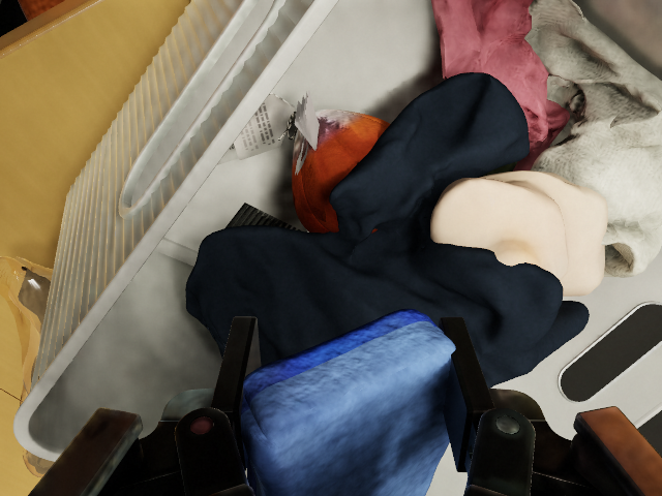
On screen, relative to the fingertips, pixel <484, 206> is higher.
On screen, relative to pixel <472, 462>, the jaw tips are higher.
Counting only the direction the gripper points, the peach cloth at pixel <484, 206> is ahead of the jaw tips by 111 mm.
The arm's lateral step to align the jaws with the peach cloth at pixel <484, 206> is 69 mm to the right.
